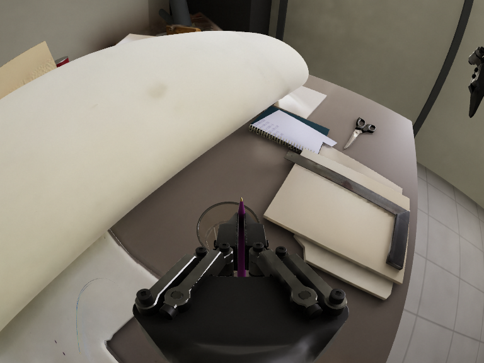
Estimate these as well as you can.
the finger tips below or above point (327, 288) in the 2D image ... above
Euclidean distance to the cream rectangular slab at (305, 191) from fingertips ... 0.306 metres
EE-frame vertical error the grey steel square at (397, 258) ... down 0.174 metres
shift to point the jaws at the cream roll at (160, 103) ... left 0.129 metres; up 0.103 metres
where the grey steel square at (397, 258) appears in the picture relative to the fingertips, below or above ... below
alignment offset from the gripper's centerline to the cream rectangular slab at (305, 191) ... right 0.138 metres; down 0.084 metres
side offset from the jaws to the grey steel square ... right 0.319 metres
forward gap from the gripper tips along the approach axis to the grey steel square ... 0.108 metres
